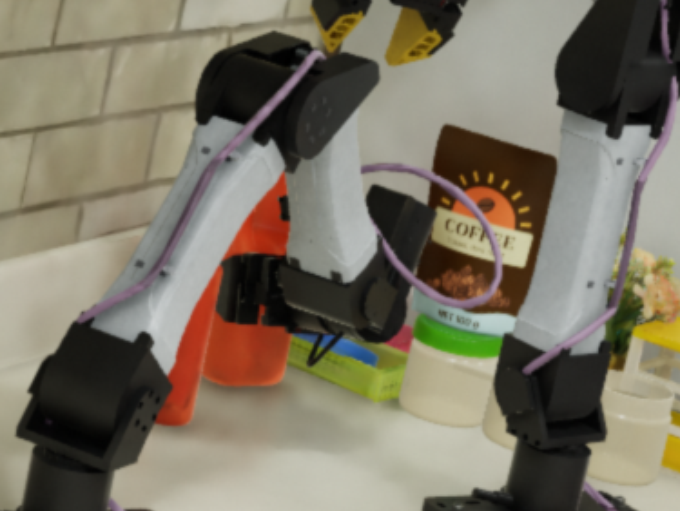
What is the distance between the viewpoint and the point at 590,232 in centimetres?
231.9

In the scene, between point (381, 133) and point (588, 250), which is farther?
point (381, 133)

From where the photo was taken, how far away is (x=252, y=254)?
2.522 meters

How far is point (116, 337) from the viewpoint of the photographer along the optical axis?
209.5 centimetres

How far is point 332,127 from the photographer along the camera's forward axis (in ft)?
7.263

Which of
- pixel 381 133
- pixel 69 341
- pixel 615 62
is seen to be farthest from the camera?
pixel 381 133

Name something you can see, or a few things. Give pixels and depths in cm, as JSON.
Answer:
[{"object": "green lid", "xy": [468, 343], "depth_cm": 261.1}]

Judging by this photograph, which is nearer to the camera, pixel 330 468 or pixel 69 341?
pixel 69 341

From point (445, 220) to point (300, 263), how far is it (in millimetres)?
299

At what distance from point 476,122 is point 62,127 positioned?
19.64 inches

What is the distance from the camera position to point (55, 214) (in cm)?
256.3

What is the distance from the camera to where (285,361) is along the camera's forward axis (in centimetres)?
264.1

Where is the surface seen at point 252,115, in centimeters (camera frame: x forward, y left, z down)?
(217.7, 6.5, -10.6)

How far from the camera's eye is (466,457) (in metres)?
2.560

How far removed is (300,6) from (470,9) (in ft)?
0.555

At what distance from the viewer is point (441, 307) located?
2.644m

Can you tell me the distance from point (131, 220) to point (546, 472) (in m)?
0.535

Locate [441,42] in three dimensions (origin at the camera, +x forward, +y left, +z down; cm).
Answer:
(251.3, -8.8, -18.5)
